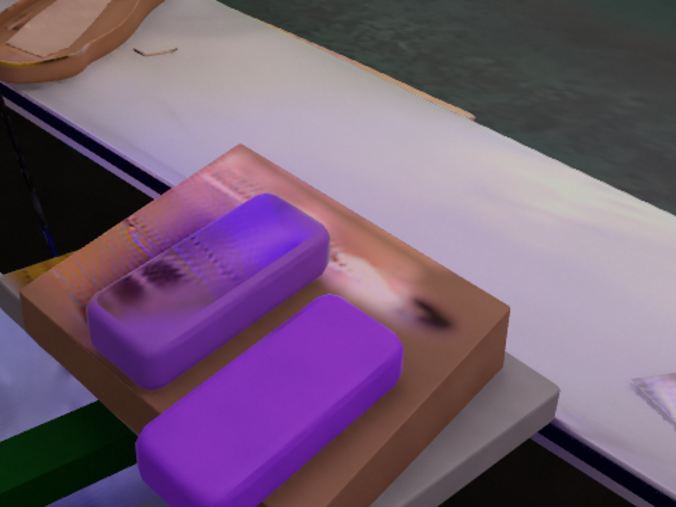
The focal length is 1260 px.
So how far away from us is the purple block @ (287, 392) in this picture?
0.497 m

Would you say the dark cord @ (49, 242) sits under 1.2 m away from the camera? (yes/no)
Yes

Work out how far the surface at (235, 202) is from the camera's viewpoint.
0.650 m

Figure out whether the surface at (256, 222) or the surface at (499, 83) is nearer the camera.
The surface at (256, 222)

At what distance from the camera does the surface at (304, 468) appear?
0.493 m

